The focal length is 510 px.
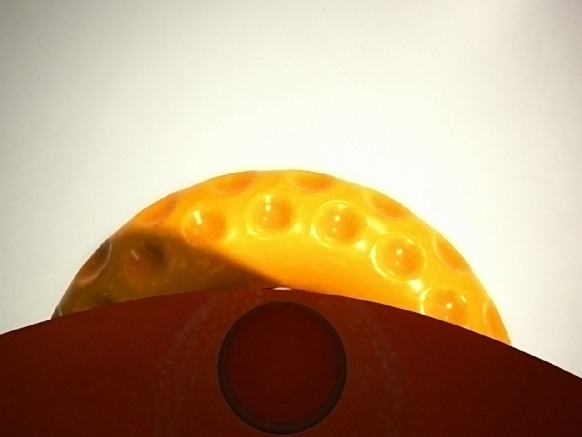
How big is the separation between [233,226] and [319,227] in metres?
0.015

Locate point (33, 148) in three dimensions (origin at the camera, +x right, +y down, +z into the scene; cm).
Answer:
(-9.4, -2.5, 18.4)

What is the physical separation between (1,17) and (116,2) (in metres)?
0.044

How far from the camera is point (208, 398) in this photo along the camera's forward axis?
4.97 inches

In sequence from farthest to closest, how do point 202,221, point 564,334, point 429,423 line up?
point 564,334, point 202,221, point 429,423

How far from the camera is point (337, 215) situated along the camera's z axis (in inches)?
3.54

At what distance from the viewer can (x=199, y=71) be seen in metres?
0.189

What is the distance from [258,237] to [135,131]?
11.6cm

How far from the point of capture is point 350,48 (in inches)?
7.54

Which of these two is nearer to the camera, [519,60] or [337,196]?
[337,196]

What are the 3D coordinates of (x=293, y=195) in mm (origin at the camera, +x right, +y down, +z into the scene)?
(0, -4, 90)

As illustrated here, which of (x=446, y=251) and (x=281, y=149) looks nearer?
(x=446, y=251)

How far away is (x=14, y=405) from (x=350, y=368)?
11.7cm

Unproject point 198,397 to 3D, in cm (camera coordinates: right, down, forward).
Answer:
(-2.1, 4.1, 11.5)

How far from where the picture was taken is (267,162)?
0.605ft

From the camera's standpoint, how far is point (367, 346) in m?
0.092

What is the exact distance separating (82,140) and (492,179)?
150 millimetres

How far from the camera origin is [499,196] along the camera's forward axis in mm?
183

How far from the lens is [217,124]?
0.186 meters

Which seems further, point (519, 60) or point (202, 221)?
point (519, 60)

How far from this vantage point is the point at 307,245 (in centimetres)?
8.8

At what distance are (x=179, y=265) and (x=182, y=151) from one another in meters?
0.105

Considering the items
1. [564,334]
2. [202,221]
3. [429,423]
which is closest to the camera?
[429,423]
